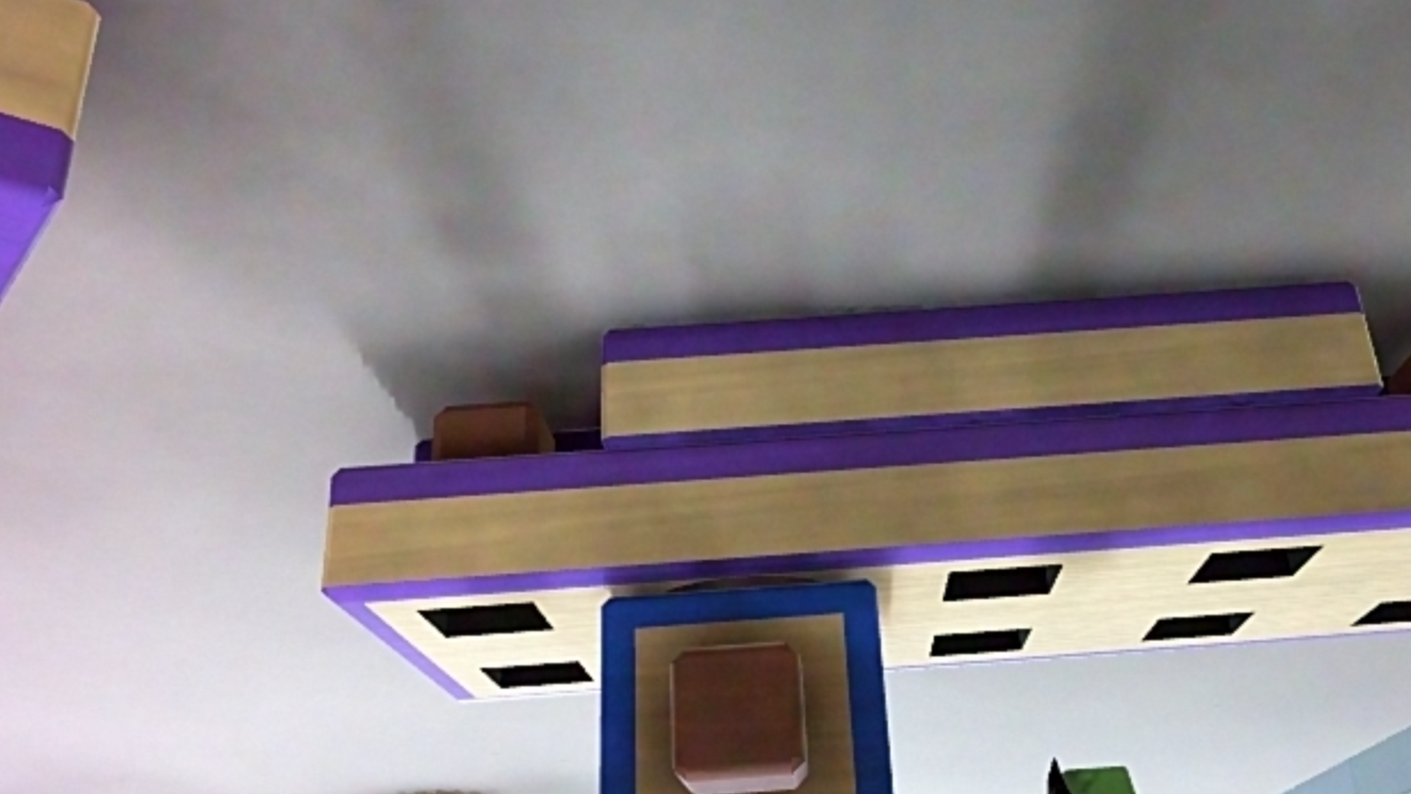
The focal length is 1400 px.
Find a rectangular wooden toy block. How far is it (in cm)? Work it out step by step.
Position in the image: (978, 349)
Edge pixels: (601, 389), (1369, 338)
Size in pixels = sqrt((1369 - 601)^2 + (389 - 338)^2) = 770 px
Physical size: about 9.5 cm
Depth = focal length * physical size / size in pixels = 1400 * 9.5 / 770 = 17.3 cm
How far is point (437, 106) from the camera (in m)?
0.13
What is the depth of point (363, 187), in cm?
14.3
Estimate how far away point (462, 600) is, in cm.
16.4
